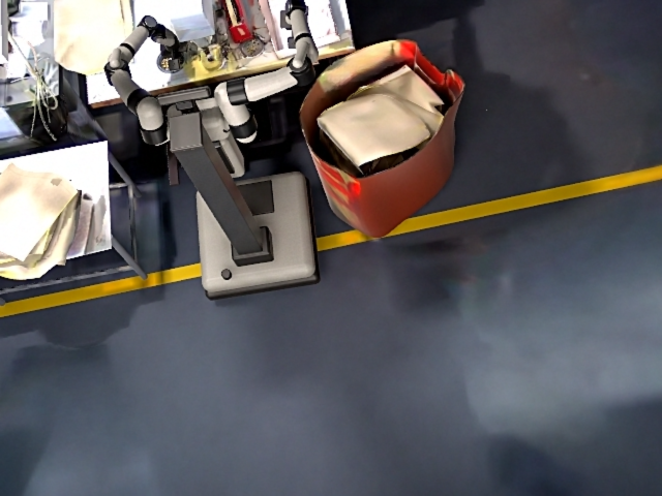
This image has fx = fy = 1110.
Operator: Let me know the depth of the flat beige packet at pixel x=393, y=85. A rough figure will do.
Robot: It's roughly 4.5 metres from the lens.
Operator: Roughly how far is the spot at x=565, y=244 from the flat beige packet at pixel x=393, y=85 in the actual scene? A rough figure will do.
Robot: I get 1.0 metres.
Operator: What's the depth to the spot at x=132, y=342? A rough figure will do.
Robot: 4.7 metres or so.
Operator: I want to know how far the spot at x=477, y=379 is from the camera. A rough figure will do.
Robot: It's 4.4 metres away.
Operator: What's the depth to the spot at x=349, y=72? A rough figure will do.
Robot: 4.5 metres, roughly.
